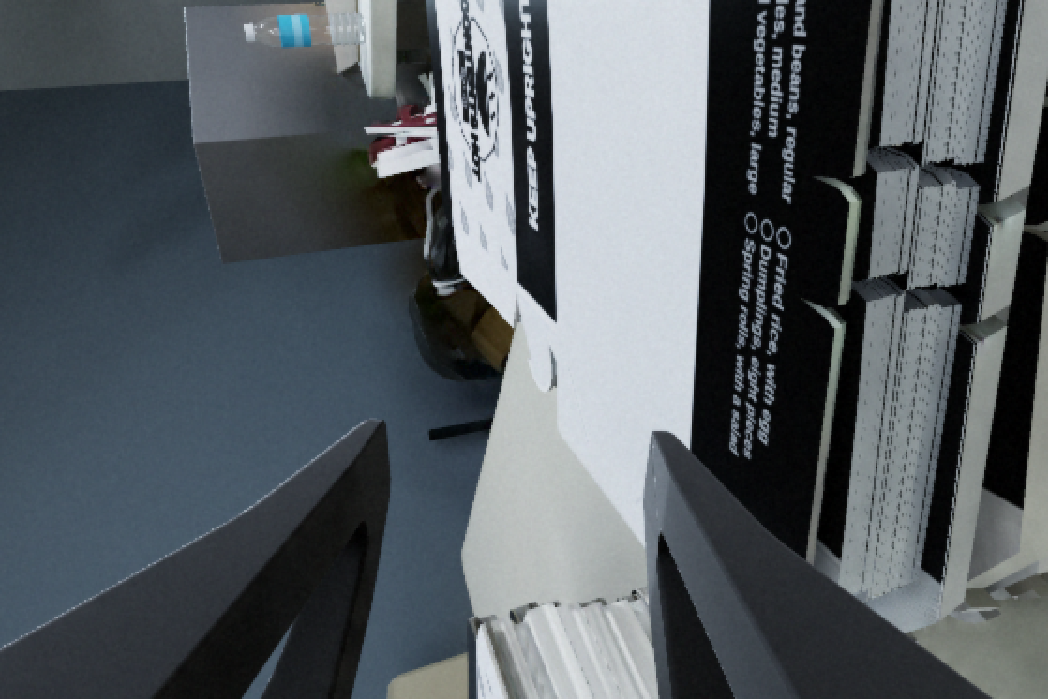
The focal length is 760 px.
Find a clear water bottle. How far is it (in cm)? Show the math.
Position in the image: (289, 25)
Edge pixels: (245, 33), (365, 28)
Apparent span = sqrt((365 - 245)^2 + (33 - 28)^2) = 120 px
Physical span: about 20.3 cm
Distance = focal length * physical span / apparent span = 760 * 20.3 / 120 = 128.6 cm
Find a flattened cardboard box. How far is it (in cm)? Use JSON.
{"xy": [915, 611], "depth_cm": 19.3}
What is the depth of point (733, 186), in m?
0.18
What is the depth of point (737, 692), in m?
0.07
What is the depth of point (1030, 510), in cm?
17.6
